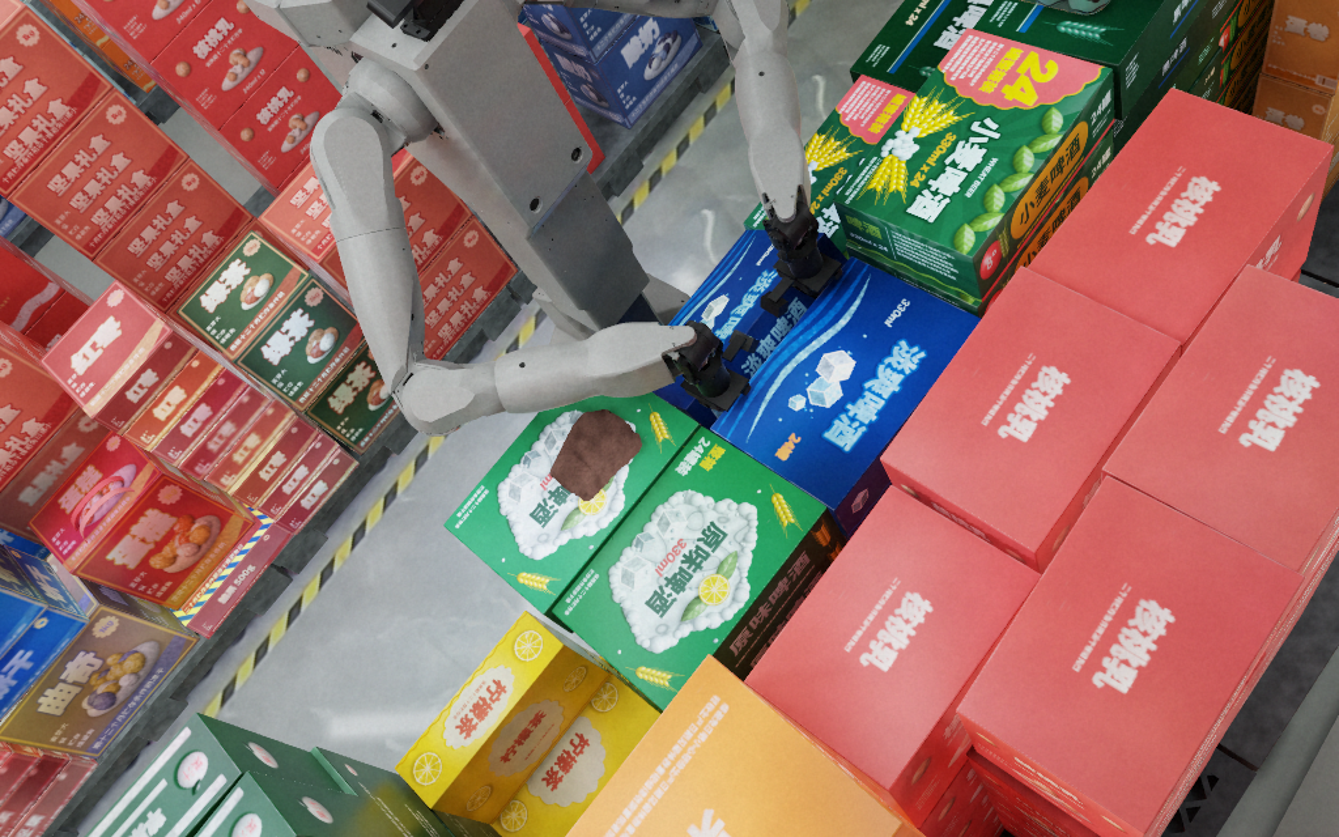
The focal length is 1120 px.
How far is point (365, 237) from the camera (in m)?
1.771
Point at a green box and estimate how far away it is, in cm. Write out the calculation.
Position in the image: (283, 343)
Edges: (216, 269), (335, 374)
Size in pixels = √((335 − 216)² + (374 − 269)²) = 159 px
Real size ≈ 41.6 cm
Distance = focal length × real size ÷ size in pixels = 1120 × 41.6 ÷ 159 = 293.0 cm
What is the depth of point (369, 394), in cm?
325.1
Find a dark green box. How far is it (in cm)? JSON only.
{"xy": [1114, 42], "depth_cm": 179.9}
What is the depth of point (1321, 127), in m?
2.347
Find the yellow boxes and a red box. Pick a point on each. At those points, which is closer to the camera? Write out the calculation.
Yellow boxes: pixel (488, 740), depth ≈ 214.0 cm
Red box: pixel (1197, 181), depth ≈ 159.8 cm
Depths: 159.8 < 214.0
Closer: red box
